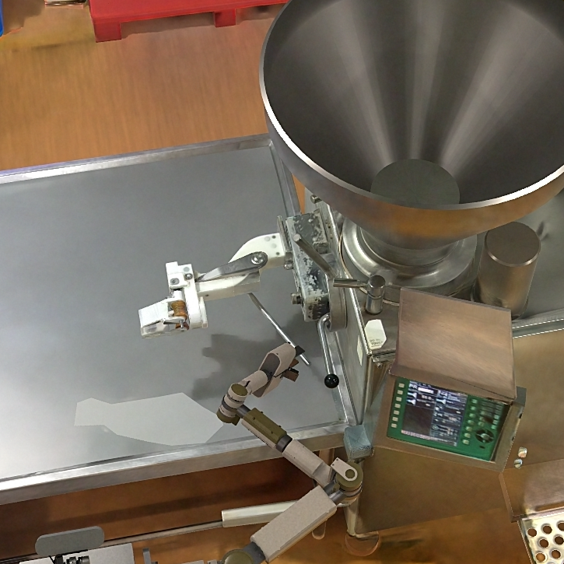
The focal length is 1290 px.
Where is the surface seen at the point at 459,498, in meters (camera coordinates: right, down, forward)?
(0.583, 0.711, 4.227)

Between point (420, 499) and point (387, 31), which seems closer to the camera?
point (387, 31)

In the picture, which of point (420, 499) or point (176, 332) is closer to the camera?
point (176, 332)

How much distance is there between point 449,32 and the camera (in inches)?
128.33

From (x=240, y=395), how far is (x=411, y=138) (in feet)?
2.638

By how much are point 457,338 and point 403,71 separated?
0.699 meters

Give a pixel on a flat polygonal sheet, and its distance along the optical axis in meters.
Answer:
[187, 415], 3.722 meters

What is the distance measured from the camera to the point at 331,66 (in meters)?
3.222

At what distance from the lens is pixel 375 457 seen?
12.599ft

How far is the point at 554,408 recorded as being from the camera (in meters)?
3.797

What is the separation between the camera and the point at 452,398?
133.68 inches

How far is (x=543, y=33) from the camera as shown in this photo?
3.151 meters

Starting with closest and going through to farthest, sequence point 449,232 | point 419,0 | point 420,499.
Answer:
1. point 449,232
2. point 419,0
3. point 420,499

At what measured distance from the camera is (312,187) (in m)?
2.857

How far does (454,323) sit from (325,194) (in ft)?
1.909

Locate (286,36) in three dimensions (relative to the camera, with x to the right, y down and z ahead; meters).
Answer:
(0.011, -0.593, 3.106)

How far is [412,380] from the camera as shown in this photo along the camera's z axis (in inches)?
133.56

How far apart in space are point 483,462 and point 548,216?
0.708 meters
